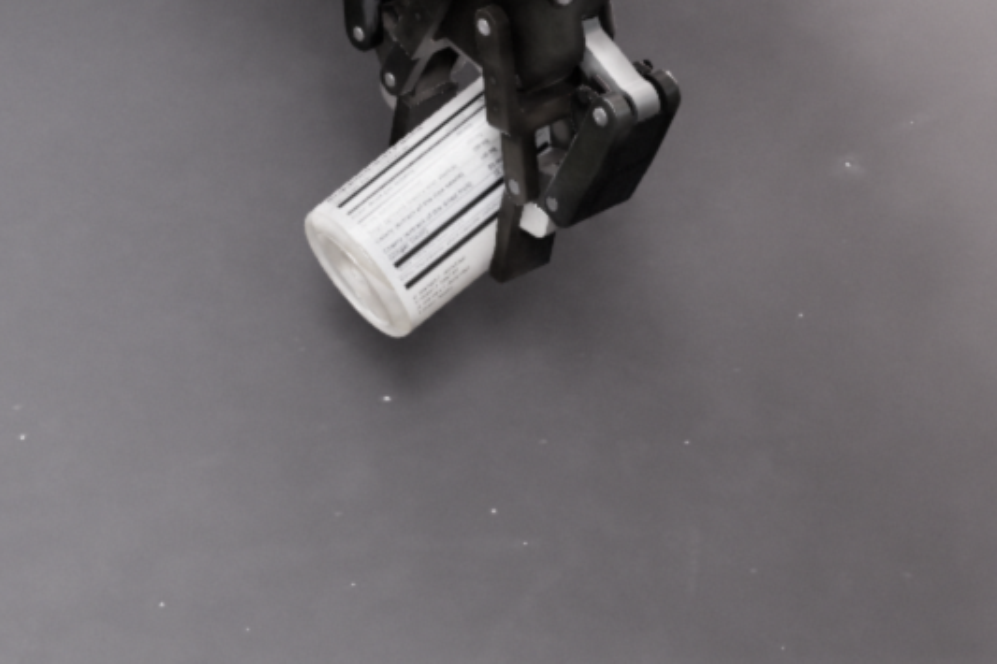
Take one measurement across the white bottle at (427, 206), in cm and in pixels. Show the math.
Actual size ≈ 5.0 cm
Opposite edges: (385, 152), (482, 274)
Size in the image = √((482 − 385)² + (274 − 152)²) = 156 px
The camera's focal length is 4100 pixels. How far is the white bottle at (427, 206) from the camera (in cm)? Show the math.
Depth = focal length × actual size / size in the image = 4100 × 5.0 / 156 = 131.4 cm
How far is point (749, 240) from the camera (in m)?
1.40
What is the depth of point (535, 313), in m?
1.38
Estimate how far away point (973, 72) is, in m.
1.46
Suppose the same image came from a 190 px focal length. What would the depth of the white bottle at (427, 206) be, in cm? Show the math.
Depth = focal length × actual size / size in the image = 190 × 5.0 / 156 = 6.1 cm
